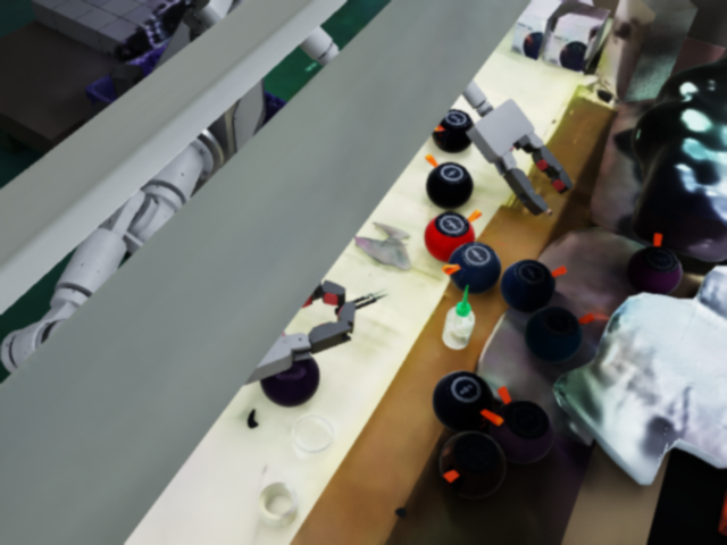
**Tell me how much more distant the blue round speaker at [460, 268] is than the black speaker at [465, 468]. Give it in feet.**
1.2

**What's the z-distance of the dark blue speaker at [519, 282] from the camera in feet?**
5.7

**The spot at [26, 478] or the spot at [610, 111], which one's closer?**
spot at [26, 478]

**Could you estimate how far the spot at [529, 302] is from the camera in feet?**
5.7

